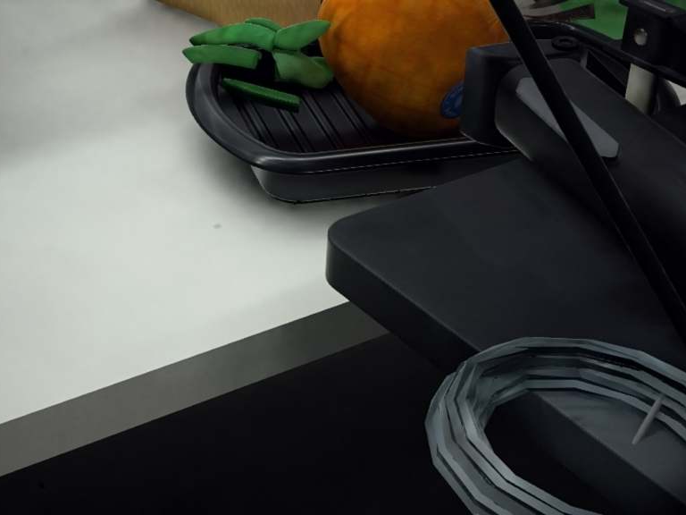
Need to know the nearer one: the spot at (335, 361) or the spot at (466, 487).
the spot at (466, 487)
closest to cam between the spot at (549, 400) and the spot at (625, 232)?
the spot at (625, 232)
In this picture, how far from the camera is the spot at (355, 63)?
82.6cm
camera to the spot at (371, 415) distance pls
193.9cm
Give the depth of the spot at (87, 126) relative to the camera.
87.5cm
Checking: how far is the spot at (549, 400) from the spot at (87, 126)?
40.1cm
